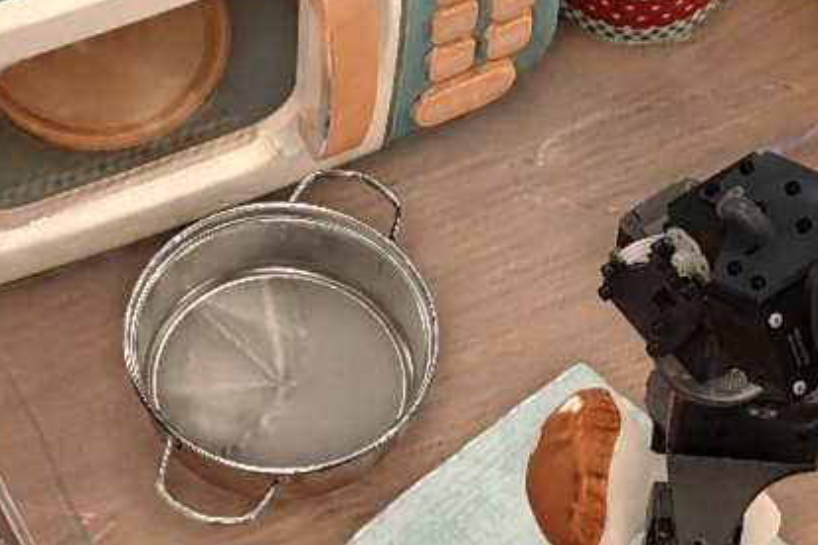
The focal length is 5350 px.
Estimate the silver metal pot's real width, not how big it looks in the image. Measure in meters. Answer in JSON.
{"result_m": 0.10}

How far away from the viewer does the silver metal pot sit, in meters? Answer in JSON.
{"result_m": 1.73}

